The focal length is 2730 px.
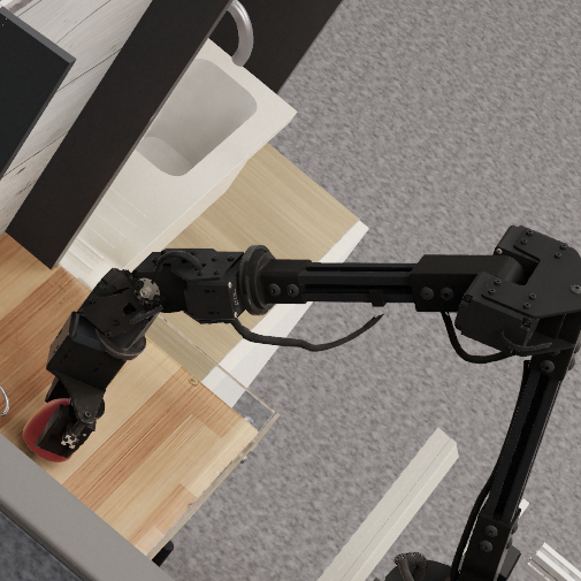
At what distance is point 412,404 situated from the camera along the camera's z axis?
320.9 centimetres

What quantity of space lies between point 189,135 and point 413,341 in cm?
89.8

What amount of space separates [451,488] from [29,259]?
112.9cm

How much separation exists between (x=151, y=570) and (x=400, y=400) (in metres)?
1.595

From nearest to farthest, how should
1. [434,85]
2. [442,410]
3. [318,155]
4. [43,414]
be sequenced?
[43,414] < [442,410] < [318,155] < [434,85]

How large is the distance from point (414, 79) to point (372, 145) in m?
0.187

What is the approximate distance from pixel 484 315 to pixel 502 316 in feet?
0.038

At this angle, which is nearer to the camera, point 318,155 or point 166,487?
point 166,487

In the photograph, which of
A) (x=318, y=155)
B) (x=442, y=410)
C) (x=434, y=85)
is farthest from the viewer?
(x=434, y=85)

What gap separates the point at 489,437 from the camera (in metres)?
3.240

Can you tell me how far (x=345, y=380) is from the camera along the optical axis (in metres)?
3.178

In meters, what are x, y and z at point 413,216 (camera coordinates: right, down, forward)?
(0.156, -0.093, 3.456)

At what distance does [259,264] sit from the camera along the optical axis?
182.9cm

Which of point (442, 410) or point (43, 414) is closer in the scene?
point (43, 414)

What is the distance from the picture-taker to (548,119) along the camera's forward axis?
3762 mm

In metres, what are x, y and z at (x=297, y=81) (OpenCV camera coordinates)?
(0.009, -0.270, 3.525)

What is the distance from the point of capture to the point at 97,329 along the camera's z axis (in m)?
1.902

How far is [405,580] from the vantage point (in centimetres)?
187.2

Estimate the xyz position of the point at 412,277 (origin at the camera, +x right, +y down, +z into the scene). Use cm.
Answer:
(7.9, -0.8, 177.5)

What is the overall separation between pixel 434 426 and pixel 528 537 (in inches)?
6.79

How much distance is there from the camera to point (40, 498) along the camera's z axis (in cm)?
161.6

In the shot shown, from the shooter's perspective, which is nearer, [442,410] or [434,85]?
[442,410]

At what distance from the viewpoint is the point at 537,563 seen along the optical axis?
7.264 feet
